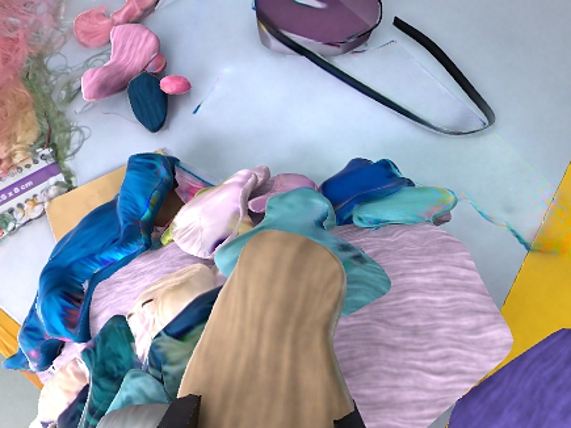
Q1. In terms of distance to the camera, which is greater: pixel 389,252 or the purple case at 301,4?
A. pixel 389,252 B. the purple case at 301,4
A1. B. the purple case at 301,4

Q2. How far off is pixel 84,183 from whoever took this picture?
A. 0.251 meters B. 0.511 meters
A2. B. 0.511 meters

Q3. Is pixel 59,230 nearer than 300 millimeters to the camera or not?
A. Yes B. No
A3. B. No

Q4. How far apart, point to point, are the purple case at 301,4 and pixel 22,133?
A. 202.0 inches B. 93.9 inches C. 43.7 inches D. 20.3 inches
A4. D. 20.3 inches

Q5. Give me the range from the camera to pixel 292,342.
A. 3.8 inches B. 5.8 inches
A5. B. 5.8 inches

